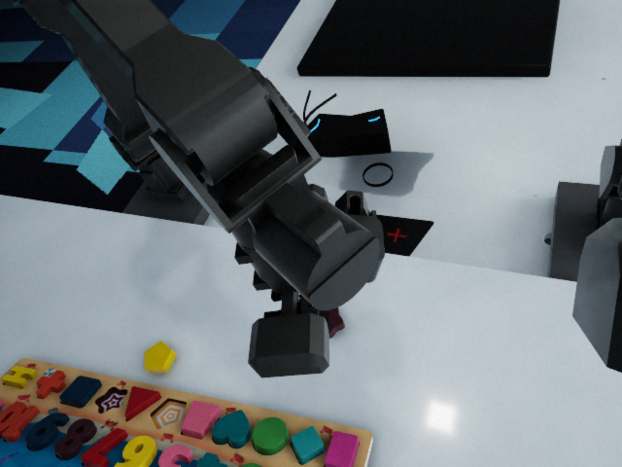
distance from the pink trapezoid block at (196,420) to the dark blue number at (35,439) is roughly 16.1 centimeters
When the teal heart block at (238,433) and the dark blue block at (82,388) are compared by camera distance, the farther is the dark blue block.
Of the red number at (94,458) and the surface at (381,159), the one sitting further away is the surface at (381,159).
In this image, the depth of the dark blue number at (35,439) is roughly 45.3 centimeters.
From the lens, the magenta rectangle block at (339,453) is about 39.6 centimeters away.
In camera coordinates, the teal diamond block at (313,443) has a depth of 40.8 centimeters.
